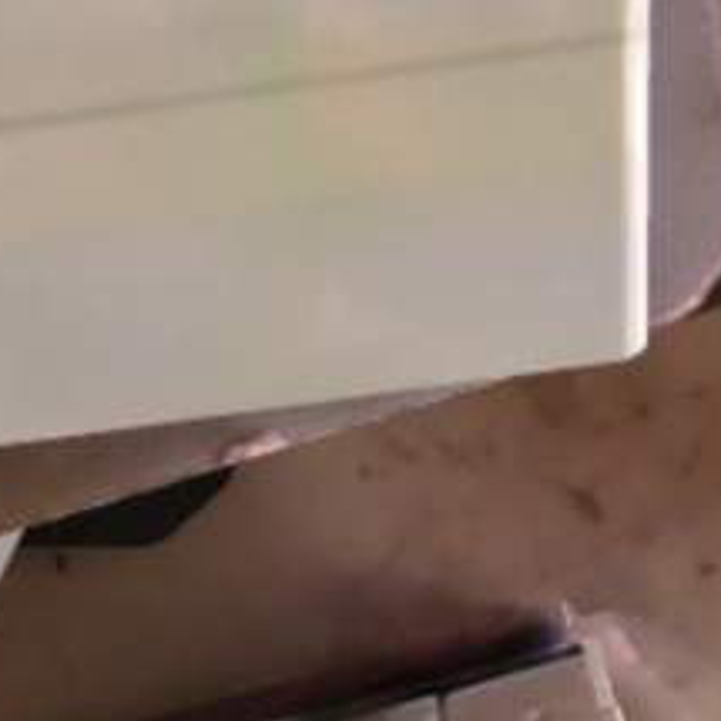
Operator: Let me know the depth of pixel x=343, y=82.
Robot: 22.1 centimetres
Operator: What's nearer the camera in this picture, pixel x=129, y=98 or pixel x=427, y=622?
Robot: Pixel x=129, y=98
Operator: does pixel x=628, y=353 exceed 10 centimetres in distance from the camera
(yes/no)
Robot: Yes
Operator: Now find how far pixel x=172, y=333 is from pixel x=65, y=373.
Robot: 3.0 centimetres
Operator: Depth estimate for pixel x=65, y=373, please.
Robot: 24.9 centimetres
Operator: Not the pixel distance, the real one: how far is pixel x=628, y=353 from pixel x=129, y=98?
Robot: 13.0 centimetres
